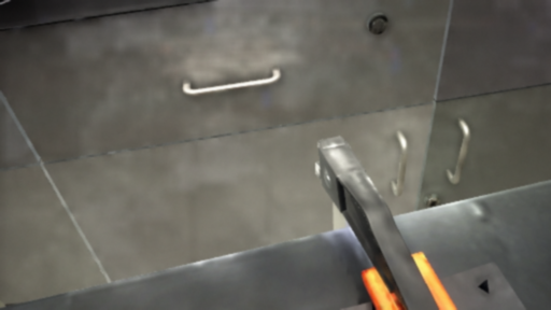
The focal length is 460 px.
The estimated depth of the clamp at (354, 198) from the camera is 8.1 inches.
Along the viewing axis, point (258, 206) lies beyond point (243, 65) by 6.0 inches.
The estimated distance from point (540, 31) to the clamp at (354, 198) is 17.8 inches.
The range from the camera to point (207, 222) is 26.0 inches.
Comparing how far point (381, 301) and point (46, 298) are from the camera, the farther is point (46, 298).
Relative to the camera, point (488, 61) sits at a depth of 21.5 inches.
